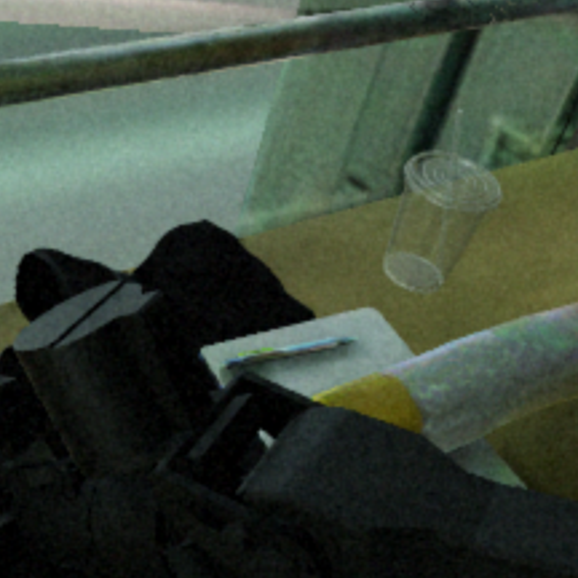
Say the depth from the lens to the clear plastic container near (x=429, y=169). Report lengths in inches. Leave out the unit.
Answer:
43.6
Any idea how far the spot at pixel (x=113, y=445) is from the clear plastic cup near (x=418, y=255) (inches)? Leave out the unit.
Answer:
27.9
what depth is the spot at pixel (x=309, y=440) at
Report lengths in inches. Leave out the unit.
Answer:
17.4
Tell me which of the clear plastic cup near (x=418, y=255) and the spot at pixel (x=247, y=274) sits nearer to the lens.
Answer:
spot at pixel (x=247, y=274)
